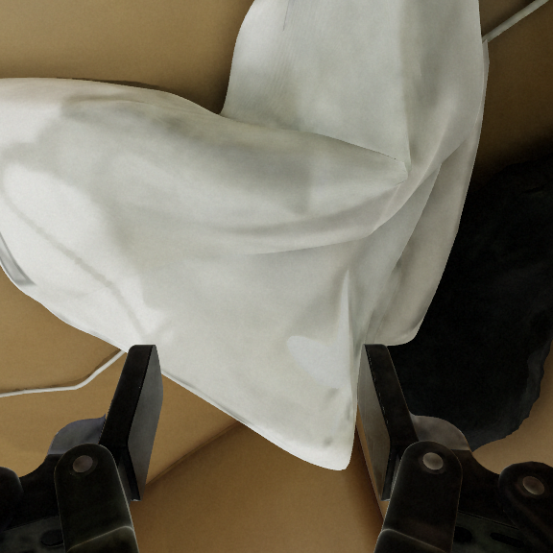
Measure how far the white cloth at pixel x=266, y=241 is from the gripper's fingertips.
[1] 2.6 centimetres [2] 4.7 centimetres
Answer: [2]
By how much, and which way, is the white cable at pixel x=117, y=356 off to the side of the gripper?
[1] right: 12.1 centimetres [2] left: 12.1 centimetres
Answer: [2]
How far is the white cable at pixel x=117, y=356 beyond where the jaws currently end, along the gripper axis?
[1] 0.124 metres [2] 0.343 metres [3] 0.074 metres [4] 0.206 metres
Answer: [4]
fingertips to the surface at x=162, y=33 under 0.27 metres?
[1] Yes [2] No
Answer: [1]
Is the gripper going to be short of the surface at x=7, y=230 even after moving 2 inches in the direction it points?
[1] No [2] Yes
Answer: [2]
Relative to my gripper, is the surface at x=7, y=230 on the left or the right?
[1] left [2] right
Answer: [1]
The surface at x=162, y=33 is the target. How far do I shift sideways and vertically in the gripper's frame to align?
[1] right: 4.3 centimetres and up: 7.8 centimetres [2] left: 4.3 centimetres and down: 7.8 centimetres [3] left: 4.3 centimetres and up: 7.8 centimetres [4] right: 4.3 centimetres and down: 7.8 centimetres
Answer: [3]
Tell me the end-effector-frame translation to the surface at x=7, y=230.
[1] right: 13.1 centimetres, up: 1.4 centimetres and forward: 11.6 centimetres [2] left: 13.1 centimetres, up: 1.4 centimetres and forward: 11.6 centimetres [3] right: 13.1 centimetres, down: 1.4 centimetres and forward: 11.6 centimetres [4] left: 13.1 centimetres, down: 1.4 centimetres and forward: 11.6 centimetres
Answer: [4]
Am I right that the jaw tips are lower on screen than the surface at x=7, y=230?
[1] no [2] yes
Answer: [2]
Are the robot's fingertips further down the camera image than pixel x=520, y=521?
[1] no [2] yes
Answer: [1]
